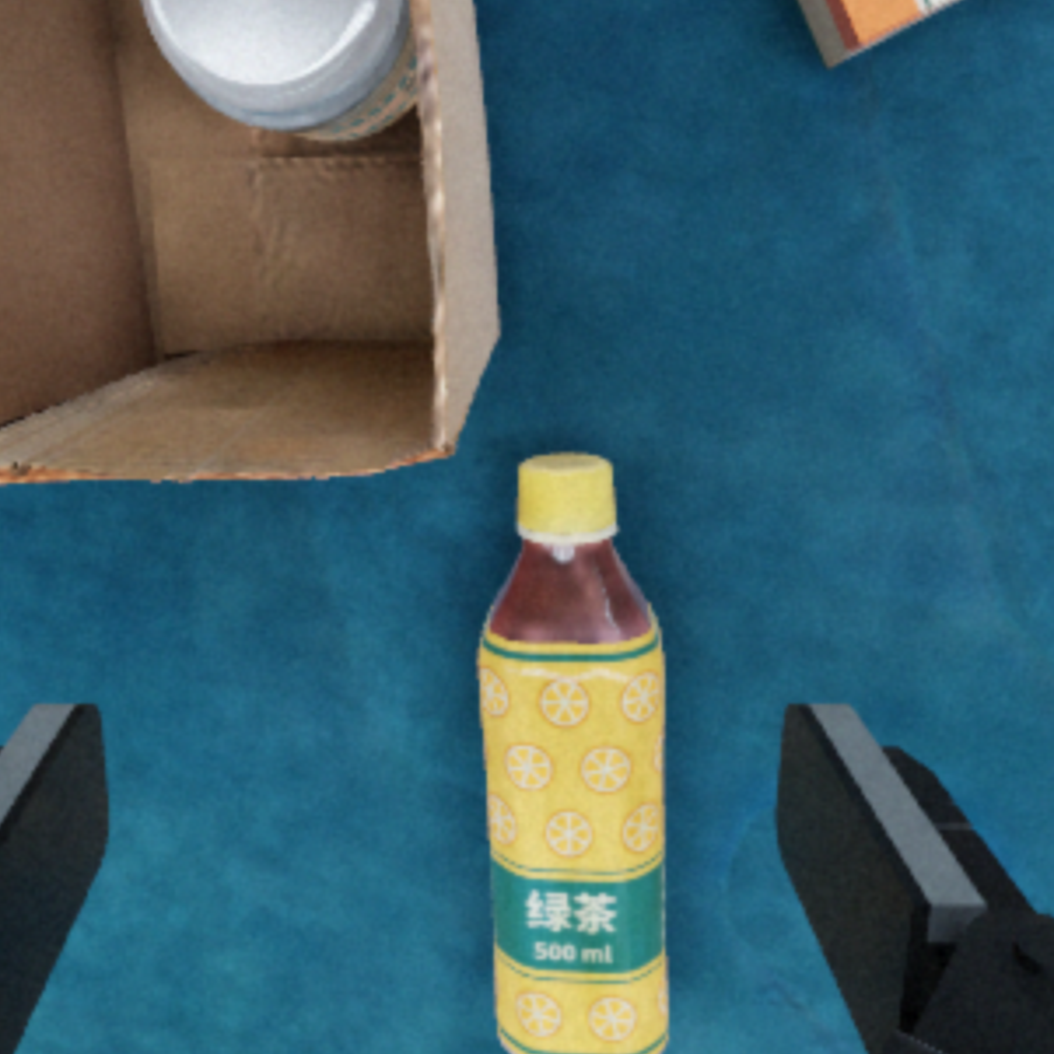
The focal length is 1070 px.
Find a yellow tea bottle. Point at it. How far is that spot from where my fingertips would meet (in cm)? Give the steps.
Where the fingertips would meet: pixel (442, 741), depth ≈ 14.1 cm
Yellow tea bottle: pixel (590, 1027), depth ≈ 33.7 cm
Forward = object depth - fingertip depth = 33.7 - 14.1 = 19.6 cm
Right of the fingertips ≈ 4.5 cm
Down from the fingertips ≈ 15.7 cm
Distance = √(forward² + right² + down²) = √(19.6² + 4.5² + 15.7²) = 25.5 cm
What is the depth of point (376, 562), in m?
0.385
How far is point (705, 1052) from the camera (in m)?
0.397
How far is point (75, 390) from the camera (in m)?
0.323
